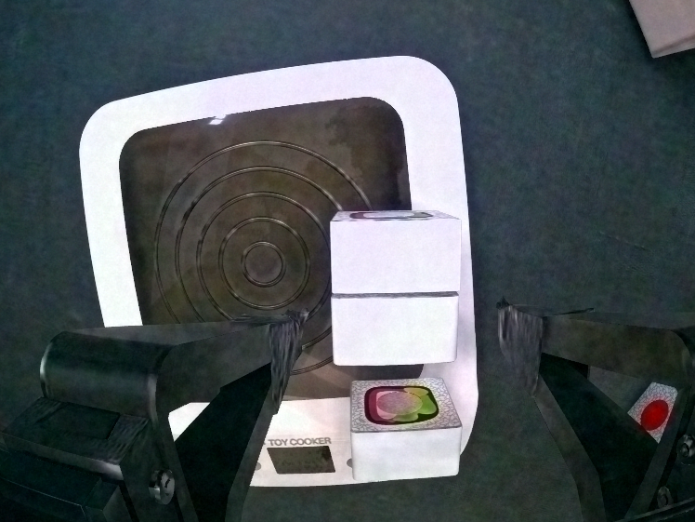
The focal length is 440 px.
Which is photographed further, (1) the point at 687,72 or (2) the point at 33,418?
(1) the point at 687,72

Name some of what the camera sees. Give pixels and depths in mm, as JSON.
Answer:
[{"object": "white sushi slice", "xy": [397, 420], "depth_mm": 139}]

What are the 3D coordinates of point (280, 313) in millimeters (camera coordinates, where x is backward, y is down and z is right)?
(-166, 20, -26)

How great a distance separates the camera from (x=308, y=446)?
0.582ft

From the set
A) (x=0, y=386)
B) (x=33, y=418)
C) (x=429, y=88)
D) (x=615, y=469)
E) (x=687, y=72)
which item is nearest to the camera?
(x=33, y=418)

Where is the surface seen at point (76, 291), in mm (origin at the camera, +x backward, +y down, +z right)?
(-205, 18, -144)

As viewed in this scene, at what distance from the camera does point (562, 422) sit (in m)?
0.090

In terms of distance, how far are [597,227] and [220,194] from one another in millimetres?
170

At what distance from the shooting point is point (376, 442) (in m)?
0.134

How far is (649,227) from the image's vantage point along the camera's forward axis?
186 mm

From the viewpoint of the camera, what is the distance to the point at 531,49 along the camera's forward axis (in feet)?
0.570

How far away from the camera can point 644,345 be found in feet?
0.201

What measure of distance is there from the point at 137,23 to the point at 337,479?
23.8 centimetres

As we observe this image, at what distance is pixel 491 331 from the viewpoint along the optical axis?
199 millimetres

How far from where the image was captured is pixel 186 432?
8.8 centimetres

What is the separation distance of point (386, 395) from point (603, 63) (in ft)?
0.592

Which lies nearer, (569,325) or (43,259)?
(569,325)

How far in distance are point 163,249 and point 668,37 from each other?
0.238 m
